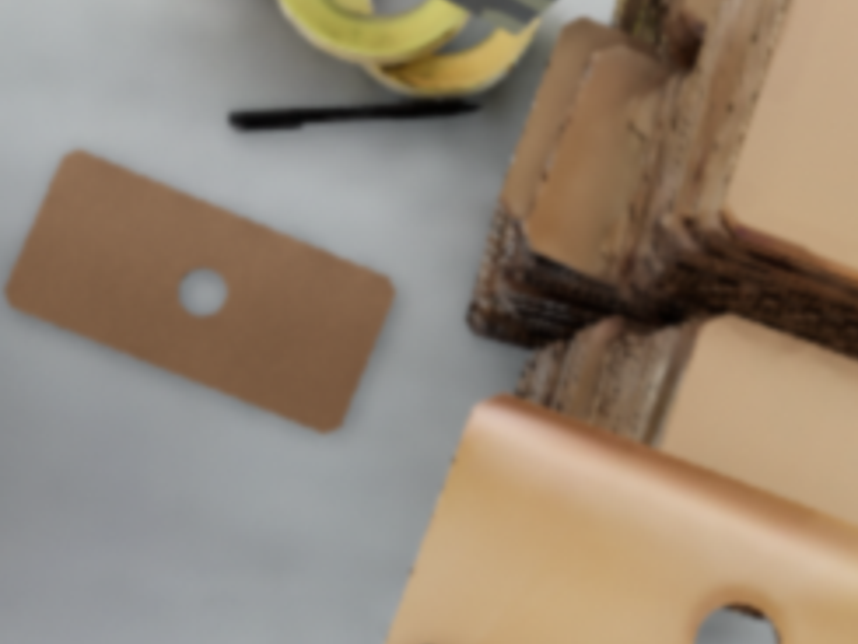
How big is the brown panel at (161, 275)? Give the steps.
True size ≈ 19.1 cm
Edges: (35, 224), (367, 360)
Size in pixels = √((367 − 35)² + (360 − 224)²) = 359 px
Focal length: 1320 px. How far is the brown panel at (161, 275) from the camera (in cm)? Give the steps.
Depth = focal length × true size / size in pixels = 1320 × 19.1 / 359 = 70.2 cm
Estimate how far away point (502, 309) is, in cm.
67.8
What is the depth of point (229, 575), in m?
0.71
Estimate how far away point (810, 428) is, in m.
0.45
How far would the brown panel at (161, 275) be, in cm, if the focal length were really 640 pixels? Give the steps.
Depth = focal length × true size / size in pixels = 640 × 19.1 / 359 = 34.1 cm
